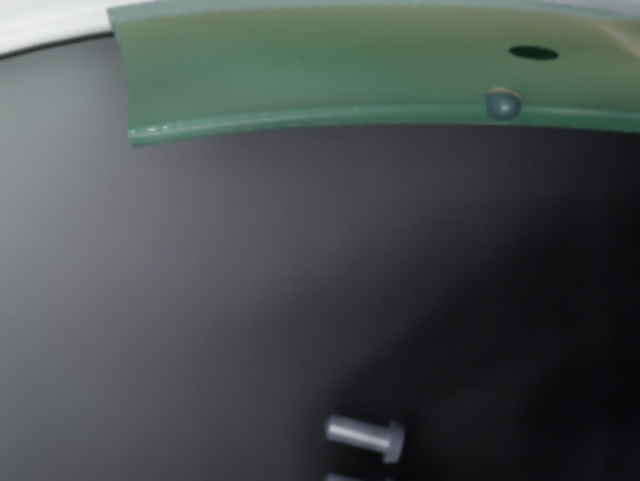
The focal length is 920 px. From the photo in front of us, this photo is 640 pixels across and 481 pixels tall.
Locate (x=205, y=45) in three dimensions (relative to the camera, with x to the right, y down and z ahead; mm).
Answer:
(-12, -20, 94)

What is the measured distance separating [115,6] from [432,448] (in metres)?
0.073

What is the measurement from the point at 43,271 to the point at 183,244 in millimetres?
19

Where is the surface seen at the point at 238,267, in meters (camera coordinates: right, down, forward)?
(-0.011, 0.004, 0.121)

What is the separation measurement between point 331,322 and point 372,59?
0.145ft

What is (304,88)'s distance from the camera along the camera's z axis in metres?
0.086

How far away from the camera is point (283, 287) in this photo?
0.122 m

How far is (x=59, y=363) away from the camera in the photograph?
0.401 ft

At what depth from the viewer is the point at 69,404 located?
12.4 cm

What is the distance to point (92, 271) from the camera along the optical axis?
0.120 meters

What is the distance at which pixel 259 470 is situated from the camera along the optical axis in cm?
12.8

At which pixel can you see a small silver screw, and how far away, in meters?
[391,439], 0.122 meters

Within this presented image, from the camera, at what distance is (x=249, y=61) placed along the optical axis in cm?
9.0

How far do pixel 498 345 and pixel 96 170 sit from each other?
5.9 centimetres

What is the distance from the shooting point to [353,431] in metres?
0.123
